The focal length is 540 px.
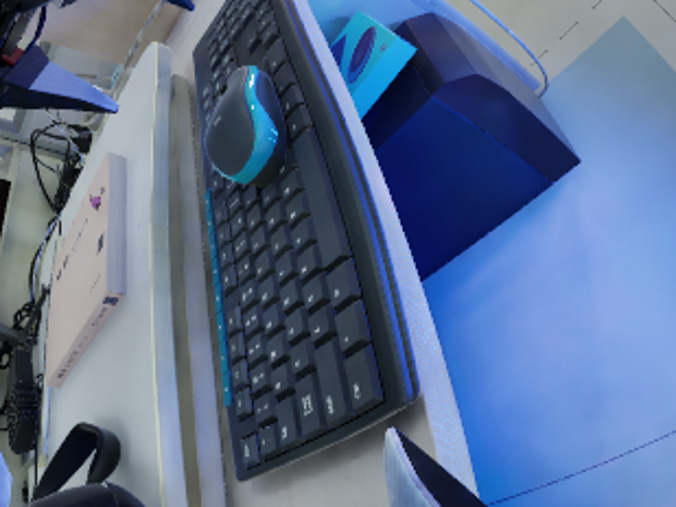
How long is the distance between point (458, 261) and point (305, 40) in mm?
880

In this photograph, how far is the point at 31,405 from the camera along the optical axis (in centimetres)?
54.6

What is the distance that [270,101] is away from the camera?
0.34 metres

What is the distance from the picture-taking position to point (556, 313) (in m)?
0.97

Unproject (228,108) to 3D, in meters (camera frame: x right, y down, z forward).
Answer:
(-0.067, -0.094, 0.330)

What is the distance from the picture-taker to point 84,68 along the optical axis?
32.17 inches

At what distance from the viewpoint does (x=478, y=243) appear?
1.16m

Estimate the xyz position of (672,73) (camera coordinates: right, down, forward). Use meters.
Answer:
(0.651, -0.345, 0.862)

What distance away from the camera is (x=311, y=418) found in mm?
258

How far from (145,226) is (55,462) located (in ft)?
0.67

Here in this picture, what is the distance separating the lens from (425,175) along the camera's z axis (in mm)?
937

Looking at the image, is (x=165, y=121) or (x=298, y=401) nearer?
(x=298, y=401)

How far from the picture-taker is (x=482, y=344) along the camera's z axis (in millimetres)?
1082

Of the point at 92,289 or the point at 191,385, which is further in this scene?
the point at 92,289

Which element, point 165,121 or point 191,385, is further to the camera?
point 165,121

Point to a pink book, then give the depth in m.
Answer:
(101, 258), 0.418 m

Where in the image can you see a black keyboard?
[329, 285]

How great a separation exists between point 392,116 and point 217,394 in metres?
0.60

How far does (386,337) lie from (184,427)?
18.7 cm
